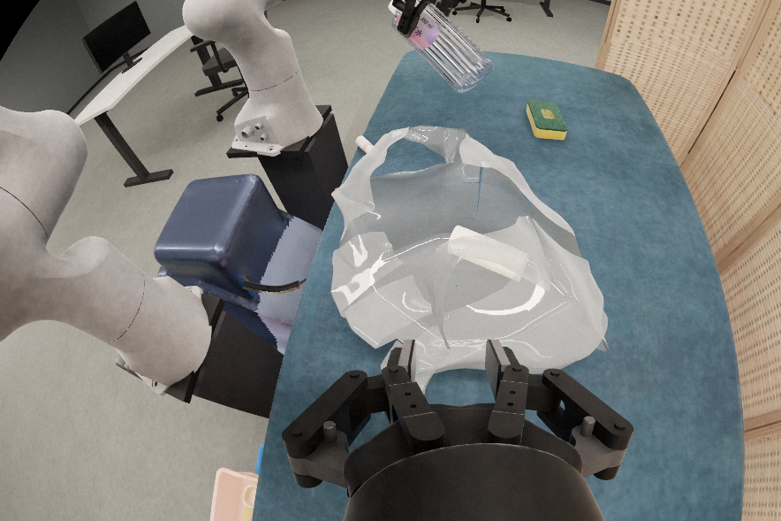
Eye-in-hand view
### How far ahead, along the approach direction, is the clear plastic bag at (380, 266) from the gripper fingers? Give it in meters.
0.176

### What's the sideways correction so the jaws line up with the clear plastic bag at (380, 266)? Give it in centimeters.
left: 6.8

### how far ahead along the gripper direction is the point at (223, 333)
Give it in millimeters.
241

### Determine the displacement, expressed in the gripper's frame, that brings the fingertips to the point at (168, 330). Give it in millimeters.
left: 362, down: 49, forward: 143

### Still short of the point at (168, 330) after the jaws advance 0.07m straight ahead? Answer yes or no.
yes

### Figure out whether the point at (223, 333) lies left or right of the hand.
left

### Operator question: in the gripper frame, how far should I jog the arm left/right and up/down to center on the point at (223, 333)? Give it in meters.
left: 0.339, down: 0.091

